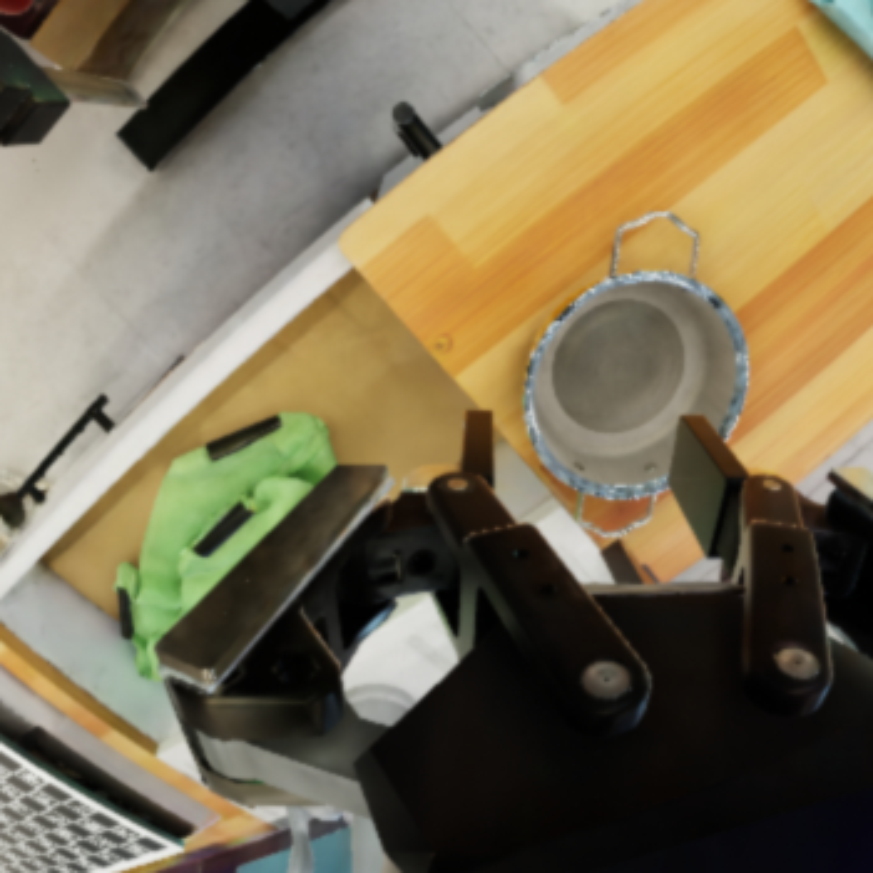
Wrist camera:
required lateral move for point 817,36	Right.
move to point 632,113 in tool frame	1.3 inches right, then 3.6 inches up, then 4.3 inches forward.
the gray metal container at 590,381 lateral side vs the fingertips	Right.
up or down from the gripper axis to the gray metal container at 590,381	Down.
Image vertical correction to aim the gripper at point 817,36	Up.
